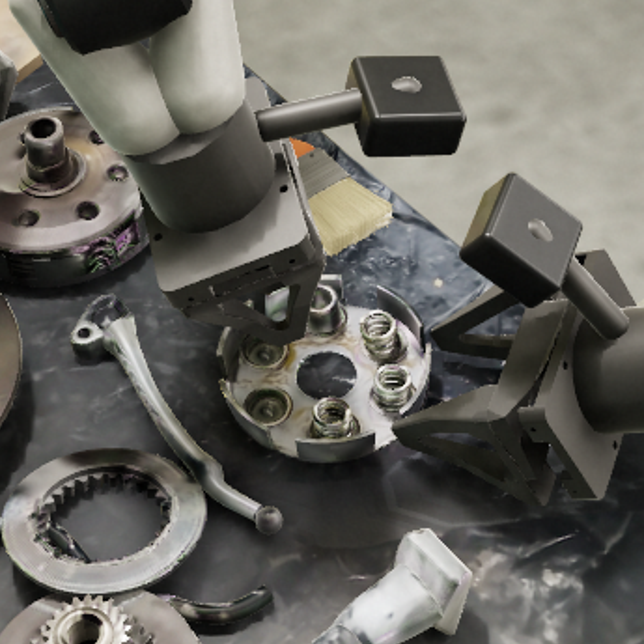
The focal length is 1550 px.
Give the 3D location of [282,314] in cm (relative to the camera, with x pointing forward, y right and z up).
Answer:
(81.7, -2.1, 0.4)

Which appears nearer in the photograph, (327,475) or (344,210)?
(327,475)

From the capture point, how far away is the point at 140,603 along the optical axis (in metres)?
0.688

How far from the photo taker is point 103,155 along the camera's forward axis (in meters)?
0.853

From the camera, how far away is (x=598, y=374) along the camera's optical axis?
679 millimetres

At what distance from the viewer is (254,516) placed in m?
0.732

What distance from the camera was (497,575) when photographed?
71.7cm

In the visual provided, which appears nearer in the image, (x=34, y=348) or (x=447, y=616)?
(x=447, y=616)

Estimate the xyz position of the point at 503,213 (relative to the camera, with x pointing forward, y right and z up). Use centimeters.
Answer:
(64.5, 7.5, 4.5)

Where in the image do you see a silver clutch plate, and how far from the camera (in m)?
(379,435), 0.766 m

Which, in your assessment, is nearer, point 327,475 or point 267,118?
point 267,118

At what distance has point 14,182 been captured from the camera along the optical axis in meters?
0.842

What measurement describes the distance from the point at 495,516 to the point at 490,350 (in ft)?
0.289

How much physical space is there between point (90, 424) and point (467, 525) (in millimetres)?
197

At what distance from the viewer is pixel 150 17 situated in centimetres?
59.0

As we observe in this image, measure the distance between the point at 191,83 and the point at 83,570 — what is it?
23.2 centimetres

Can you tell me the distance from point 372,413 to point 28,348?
7.34 inches

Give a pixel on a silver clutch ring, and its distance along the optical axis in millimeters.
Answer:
[176,495], 736 millimeters

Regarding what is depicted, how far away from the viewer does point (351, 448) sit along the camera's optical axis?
0.749 metres

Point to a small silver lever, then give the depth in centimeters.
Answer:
(90, 336), 79.8 centimeters
